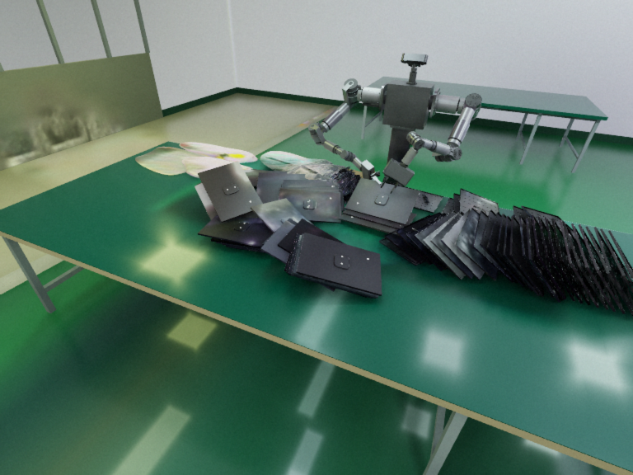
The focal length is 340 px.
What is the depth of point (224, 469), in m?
1.588
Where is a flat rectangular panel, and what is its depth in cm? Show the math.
Pixel: (393, 205)
Endpoints: (353, 192), (412, 208)
Size in pixels = sqrt((412 - 353)^2 + (208 - 192)^2) = 61 px
Real size ≈ 37.1 cm
Depth = focal length * real size / size in pixels = 340 * 37.1 / 61 = 206.8 cm
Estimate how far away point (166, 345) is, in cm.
214.4
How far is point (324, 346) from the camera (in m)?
1.255
